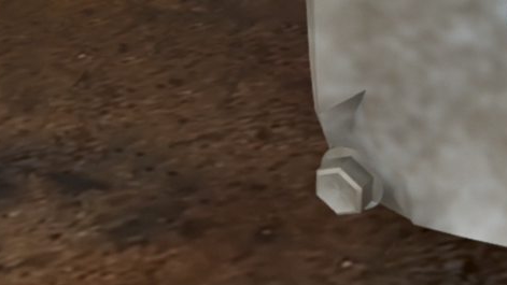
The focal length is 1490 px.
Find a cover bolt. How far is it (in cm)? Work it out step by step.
Location: (343, 194)
Edge pixels: (321, 158), (371, 207)
Apparent size = sqrt((371 - 321)**2 + (207 - 158)**2) = 70 px
Physical size ~ 1.5 cm
Distance = focal length * physical size / apparent size = 1490 * 1.5 / 70 = 31.9 cm
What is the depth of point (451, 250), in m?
0.336
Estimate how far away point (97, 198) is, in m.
0.366
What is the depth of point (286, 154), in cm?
37.4
